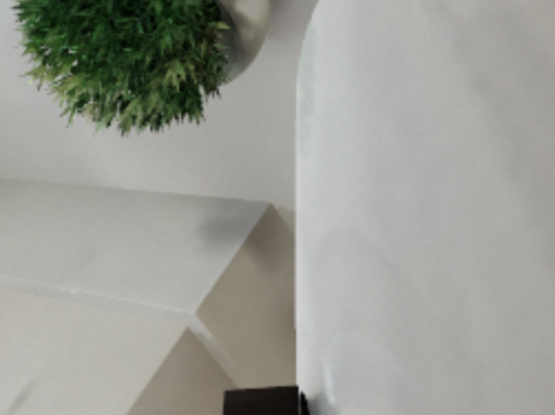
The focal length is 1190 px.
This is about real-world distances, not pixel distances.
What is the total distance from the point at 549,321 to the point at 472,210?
0.057ft

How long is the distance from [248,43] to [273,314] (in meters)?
0.276

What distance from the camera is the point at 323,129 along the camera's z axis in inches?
5.12

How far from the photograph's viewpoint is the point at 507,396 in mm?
70

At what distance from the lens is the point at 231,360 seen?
2.731ft

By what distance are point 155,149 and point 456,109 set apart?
786mm

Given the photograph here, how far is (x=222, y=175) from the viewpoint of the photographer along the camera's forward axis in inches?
33.77

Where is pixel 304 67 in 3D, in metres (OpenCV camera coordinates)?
(0.004, -0.019, 0.158)

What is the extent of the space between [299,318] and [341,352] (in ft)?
0.075

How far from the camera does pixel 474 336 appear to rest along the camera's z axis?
76mm

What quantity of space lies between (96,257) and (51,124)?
0.114 m

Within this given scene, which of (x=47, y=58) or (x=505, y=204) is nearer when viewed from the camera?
(x=505, y=204)

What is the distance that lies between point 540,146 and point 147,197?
2.806 ft

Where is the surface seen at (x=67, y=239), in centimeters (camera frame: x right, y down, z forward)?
(-16.6, 2.5, 94.7)

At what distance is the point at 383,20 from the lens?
13.0 centimetres

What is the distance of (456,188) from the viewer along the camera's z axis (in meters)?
0.092

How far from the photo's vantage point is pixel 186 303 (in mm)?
813

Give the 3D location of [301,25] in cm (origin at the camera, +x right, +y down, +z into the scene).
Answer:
(1.4, -10.3, 67.5)

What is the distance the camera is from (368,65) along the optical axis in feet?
0.411
